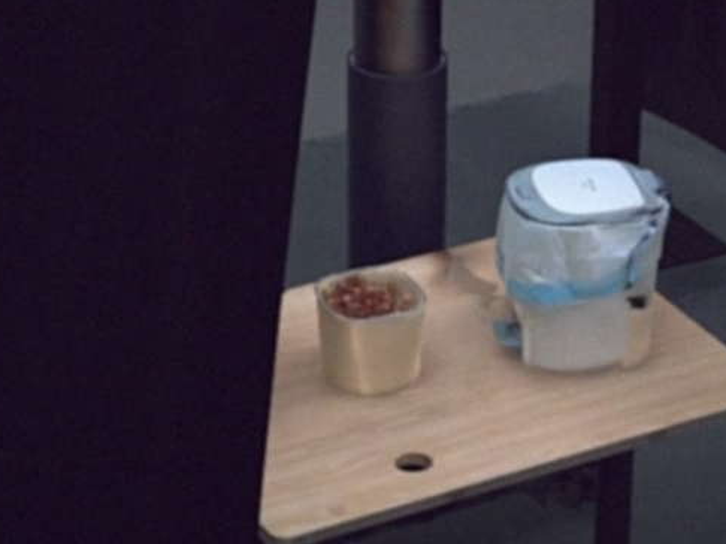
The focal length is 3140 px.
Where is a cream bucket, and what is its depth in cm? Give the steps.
Location: (398, 347)
Edges: (319, 346), (419, 353)
Apparent span = √((419 − 319)² + (353 − 346)²) = 100 px
True span ≈ 14.1 cm
Distance = focal length × true span ÷ apparent span = 3140 × 14.1 ÷ 100 = 442.7 cm
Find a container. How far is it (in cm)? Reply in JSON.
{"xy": [404, 287], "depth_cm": 446.1}
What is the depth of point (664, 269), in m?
6.014
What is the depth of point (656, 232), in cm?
439.5
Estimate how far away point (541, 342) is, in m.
4.457
